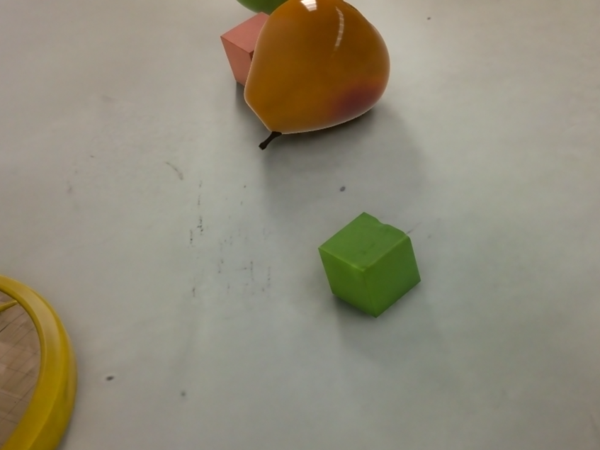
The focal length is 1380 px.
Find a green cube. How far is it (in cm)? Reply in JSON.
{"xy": [368, 272], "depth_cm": 69.5}
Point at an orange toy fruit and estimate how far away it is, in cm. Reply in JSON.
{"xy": [299, 75], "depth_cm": 80.5}
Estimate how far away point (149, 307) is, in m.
0.76
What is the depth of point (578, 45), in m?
0.86
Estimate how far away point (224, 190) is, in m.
0.83
